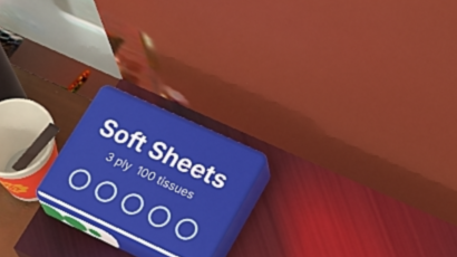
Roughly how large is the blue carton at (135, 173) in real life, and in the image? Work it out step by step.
True span ≈ 16.2 cm
Opposite edges: (66, 141), (243, 225)
Span in the image = √((243 − 66)² + (225 − 141)²) = 196 px
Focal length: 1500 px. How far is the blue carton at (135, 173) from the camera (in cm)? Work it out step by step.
Depth = focal length × true span / span in the image = 1500 × 16.2 / 196 = 124.0 cm
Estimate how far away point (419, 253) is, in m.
1.205
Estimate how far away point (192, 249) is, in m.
1.181
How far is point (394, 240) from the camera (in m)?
1.212
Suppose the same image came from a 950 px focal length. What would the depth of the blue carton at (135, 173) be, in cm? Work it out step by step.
Depth = focal length × true span / span in the image = 950 × 16.2 / 196 = 78.5 cm
